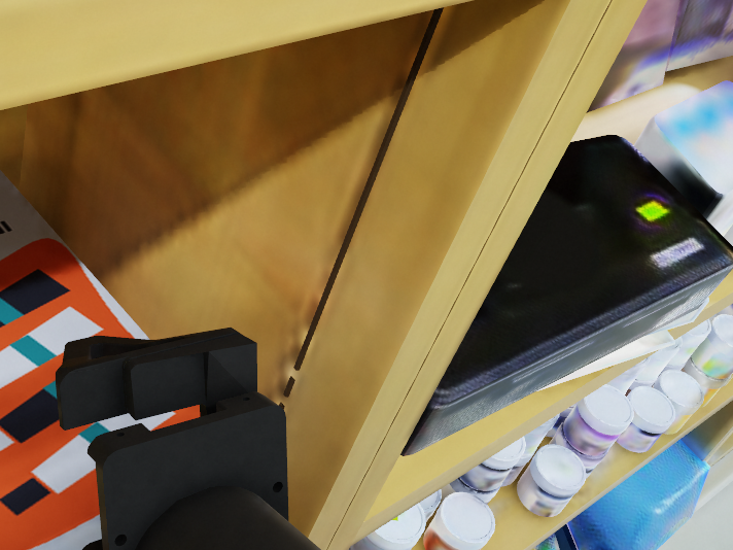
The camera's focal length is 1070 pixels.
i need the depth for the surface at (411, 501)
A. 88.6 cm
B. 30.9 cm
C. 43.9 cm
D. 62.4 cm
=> D
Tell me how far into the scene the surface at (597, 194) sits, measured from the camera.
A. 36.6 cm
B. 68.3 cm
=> B
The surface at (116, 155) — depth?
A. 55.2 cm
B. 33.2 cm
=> A
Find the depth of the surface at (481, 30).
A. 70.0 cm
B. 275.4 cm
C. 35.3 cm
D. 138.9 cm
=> C
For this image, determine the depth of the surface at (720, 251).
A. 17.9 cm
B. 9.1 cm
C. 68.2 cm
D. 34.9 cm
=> C
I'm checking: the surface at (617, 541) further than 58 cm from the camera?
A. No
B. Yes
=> B
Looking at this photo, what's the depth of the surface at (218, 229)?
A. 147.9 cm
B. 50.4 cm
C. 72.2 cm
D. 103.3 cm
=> B
